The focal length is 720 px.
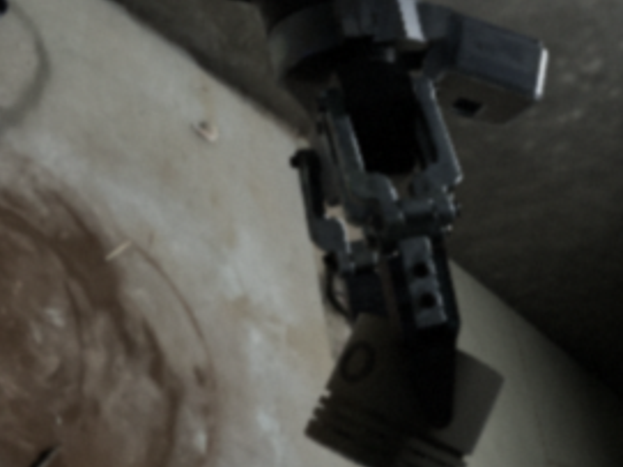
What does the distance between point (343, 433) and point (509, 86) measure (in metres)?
0.143

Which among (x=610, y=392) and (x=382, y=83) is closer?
(x=382, y=83)

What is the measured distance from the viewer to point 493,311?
1.149 metres

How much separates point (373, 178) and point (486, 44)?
0.278ft

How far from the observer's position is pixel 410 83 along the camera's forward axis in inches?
9.24

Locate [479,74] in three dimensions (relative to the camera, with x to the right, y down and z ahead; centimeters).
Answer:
(6.3, -6.1, 26.6)

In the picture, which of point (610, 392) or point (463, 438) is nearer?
point (463, 438)

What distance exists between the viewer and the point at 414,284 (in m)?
0.229

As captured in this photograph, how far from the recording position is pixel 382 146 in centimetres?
24.2

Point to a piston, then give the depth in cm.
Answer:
[410,449], 23.5 cm

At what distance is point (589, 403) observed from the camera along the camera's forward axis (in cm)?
146.0

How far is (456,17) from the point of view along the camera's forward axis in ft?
0.890

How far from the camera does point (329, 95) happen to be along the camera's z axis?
0.234 meters

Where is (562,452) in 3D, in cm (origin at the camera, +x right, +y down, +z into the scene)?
(43.4, 37.2, 115.8)

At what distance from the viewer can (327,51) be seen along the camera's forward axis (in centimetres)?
25.8

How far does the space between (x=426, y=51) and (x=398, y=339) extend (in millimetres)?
137

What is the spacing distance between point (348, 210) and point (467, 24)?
94 mm
